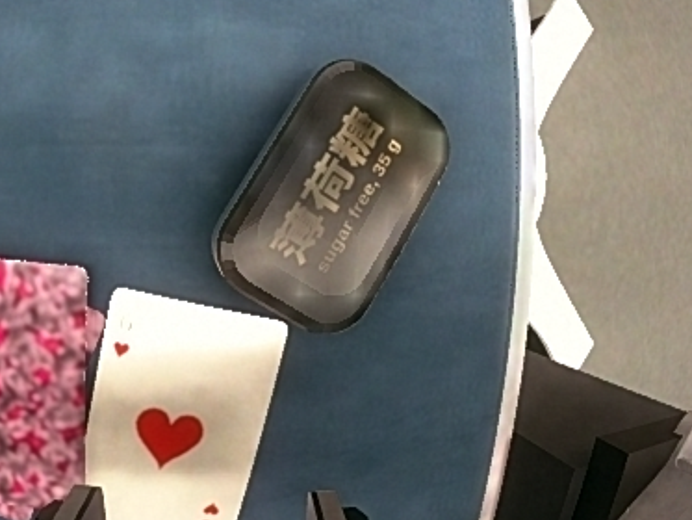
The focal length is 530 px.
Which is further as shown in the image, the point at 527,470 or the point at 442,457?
the point at 527,470

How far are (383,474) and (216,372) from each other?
7.7 centimetres

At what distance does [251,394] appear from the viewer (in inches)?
6.54

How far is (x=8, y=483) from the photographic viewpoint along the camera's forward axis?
0.14 meters

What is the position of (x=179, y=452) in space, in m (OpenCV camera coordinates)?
(-0.052, 0.065, 0.160)

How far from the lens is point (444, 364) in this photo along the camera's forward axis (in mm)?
192

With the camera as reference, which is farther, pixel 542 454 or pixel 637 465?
pixel 542 454

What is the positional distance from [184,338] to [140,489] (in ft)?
0.19

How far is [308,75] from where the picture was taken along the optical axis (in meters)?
0.16

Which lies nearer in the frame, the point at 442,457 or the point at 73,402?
the point at 73,402

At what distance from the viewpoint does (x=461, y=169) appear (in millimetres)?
185

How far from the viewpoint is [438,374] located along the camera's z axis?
0.628 ft

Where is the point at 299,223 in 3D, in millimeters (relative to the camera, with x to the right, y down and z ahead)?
(-12, -10, 140)

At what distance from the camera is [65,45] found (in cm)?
13.5

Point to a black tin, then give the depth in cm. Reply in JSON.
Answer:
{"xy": [333, 182], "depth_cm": 14.2}

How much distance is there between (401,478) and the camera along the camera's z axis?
192 millimetres

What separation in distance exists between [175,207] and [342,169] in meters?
0.05

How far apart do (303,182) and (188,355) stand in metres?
0.07
